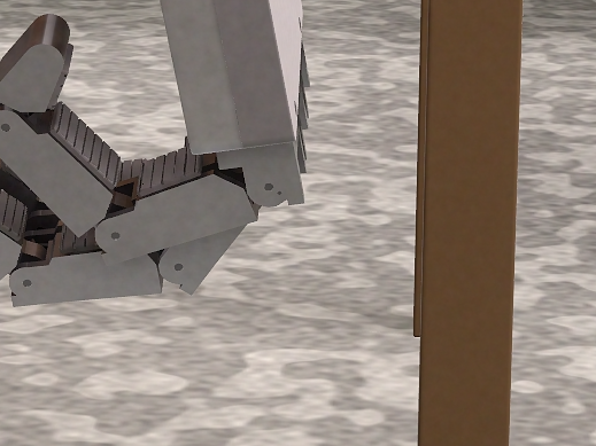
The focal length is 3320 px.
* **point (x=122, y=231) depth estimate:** 107.7 centimeters
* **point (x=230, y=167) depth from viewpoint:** 106.4 centimeters
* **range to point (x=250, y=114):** 104.7 centimeters
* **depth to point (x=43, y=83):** 105.3 centimeters
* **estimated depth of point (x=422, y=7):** 233.9 centimeters
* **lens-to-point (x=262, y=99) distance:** 104.4 centimeters
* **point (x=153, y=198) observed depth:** 107.1 centimeters
